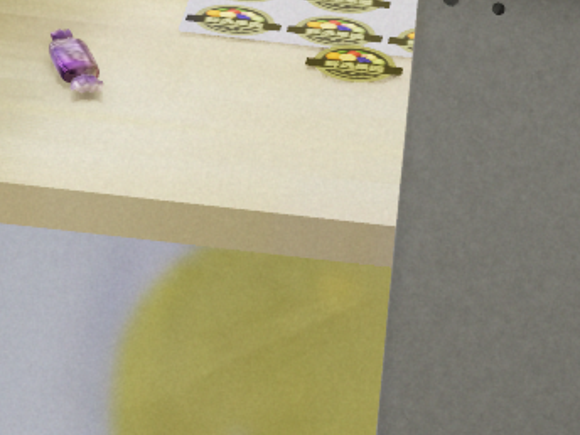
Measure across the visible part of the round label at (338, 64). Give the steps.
Real size ~ 5.3 cm
Opposite edges: (305, 64), (396, 64)
Size in the image = 396 - 305 = 91 px
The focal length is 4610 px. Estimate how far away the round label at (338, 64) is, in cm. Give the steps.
Distance = focal length * real size / size in the image = 4610 * 5.3 / 91 = 268.5 cm
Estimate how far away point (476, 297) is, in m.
2.171
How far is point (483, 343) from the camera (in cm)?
217.9
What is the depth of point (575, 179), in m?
2.130
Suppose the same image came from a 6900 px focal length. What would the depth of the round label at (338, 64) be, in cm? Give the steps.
Distance = focal length * real size / size in the image = 6900 * 5.3 / 91 = 401.9 cm
